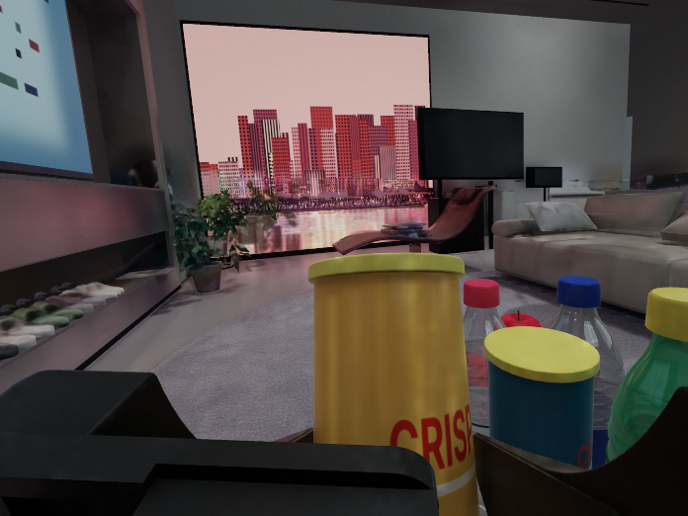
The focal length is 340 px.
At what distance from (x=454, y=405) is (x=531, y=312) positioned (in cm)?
195.5

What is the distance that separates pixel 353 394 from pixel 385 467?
0.295 feet

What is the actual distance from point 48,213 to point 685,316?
188.7 cm

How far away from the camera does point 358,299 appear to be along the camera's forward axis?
12.5 cm

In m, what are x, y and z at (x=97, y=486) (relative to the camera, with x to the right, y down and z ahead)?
(-0.024, 0.023, 0.037)

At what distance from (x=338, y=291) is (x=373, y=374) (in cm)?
3.2

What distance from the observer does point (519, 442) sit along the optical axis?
21.4 centimetres

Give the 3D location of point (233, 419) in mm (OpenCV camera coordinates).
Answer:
(-339, 516, 1148)

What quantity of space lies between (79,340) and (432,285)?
192.5 cm

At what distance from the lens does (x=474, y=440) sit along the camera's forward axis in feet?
0.449

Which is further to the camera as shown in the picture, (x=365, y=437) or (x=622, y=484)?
(x=365, y=437)

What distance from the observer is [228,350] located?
5.505 ft

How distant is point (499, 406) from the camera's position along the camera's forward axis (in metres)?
0.224

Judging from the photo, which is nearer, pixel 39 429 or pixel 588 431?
pixel 39 429

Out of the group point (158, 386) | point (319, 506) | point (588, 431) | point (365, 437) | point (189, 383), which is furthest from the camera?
point (189, 383)

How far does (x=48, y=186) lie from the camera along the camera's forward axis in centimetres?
147.6

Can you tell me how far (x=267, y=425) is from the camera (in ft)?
3.606

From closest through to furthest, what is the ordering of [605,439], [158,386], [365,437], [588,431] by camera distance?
[158,386], [365,437], [588,431], [605,439]

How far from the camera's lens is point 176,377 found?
1.469m

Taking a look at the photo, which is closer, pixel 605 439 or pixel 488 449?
pixel 488 449

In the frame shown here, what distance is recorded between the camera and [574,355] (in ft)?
0.684

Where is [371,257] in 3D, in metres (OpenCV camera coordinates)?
(0.011, 0.000, 0.123)

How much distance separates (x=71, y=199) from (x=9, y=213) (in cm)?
37.2
